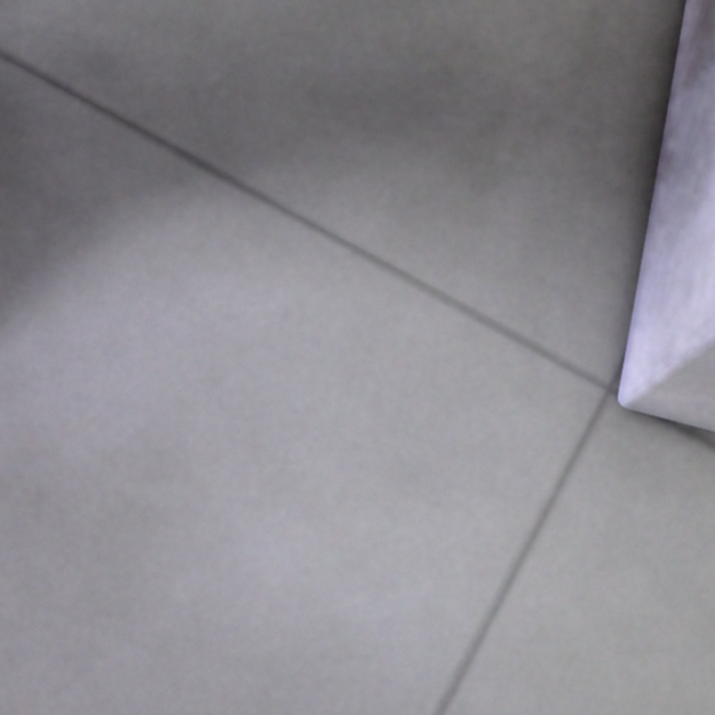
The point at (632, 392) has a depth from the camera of 40.7 centimeters.
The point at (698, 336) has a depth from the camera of 32.2 centimeters.
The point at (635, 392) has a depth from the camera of 40.4 centimeters.
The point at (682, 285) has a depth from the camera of 35.9 centimeters.
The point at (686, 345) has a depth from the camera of 33.4 centimeters.
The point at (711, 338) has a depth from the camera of 31.4 centimeters.
